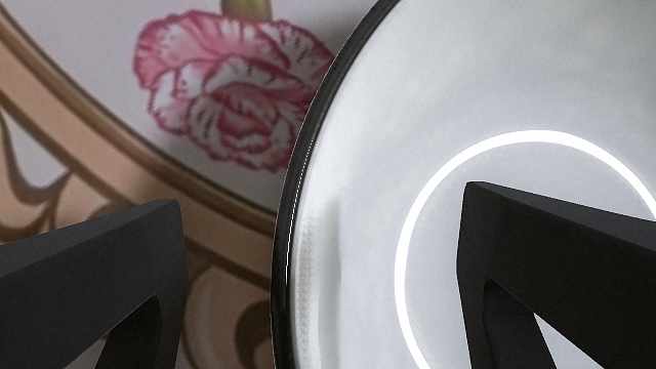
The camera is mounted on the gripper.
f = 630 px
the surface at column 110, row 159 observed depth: 5 inches.
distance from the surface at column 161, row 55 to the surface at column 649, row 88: 4 inches.
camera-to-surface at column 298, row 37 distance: 6 inches.
